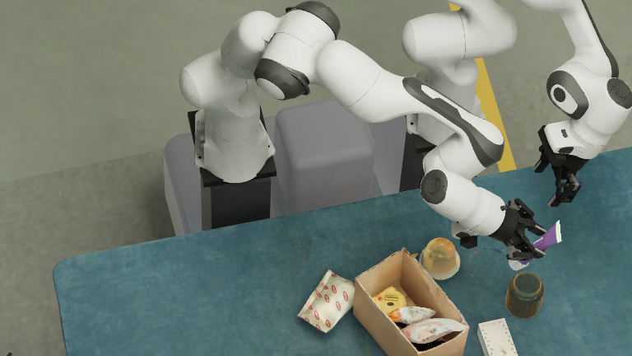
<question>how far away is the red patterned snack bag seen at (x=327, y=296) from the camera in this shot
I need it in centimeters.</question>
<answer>450 centimetres.</answer>
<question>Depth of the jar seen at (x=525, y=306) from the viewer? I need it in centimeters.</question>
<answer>447 centimetres.</answer>
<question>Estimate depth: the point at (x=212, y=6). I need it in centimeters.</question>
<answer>594 centimetres.</answer>
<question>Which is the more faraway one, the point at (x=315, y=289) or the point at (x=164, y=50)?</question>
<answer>The point at (x=164, y=50).</answer>
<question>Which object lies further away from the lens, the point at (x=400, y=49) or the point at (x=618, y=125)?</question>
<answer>The point at (x=400, y=49).</answer>
